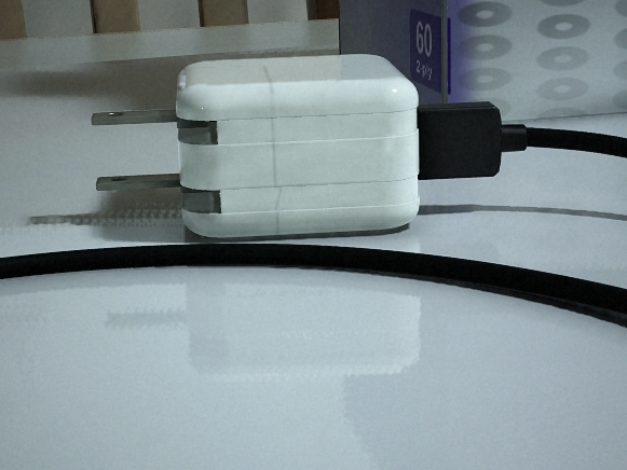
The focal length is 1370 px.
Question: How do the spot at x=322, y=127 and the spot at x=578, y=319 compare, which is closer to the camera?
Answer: The spot at x=578, y=319

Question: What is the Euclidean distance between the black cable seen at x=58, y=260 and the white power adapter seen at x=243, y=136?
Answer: 4.0 cm

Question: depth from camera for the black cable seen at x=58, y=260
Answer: 23.2 cm

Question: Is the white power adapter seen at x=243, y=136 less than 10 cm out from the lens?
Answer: No

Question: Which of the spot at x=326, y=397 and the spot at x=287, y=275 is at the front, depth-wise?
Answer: The spot at x=326, y=397

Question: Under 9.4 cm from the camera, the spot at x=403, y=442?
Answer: No

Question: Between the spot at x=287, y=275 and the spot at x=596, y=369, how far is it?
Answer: 6.3 cm

